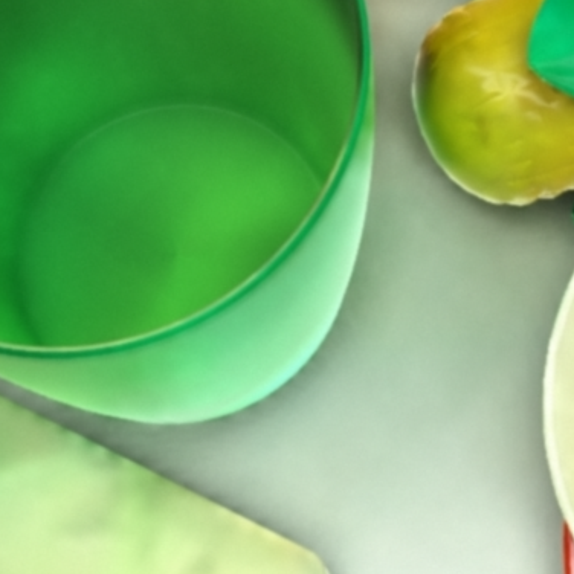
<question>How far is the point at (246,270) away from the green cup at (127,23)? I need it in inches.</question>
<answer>1.6</answer>
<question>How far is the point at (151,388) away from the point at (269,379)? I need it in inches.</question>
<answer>1.4</answer>
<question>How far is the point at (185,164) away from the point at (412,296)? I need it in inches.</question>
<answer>1.5</answer>
